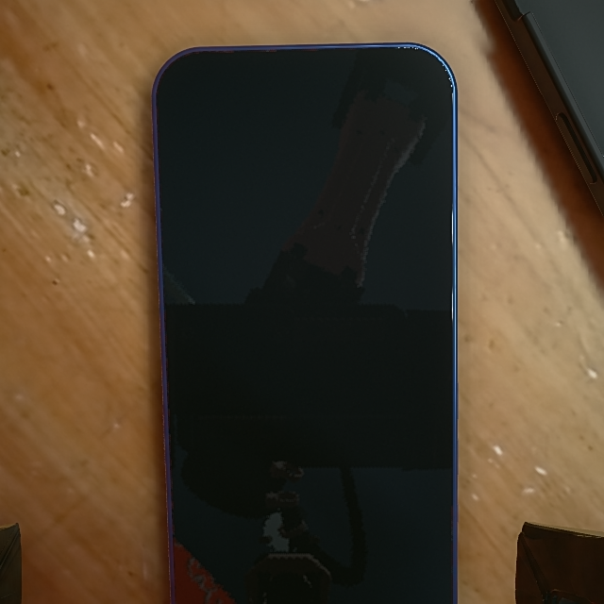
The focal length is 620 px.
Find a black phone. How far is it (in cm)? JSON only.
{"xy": [323, 459], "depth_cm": 15.0}
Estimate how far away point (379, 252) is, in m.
0.146
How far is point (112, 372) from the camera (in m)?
0.160
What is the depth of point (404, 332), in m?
0.148
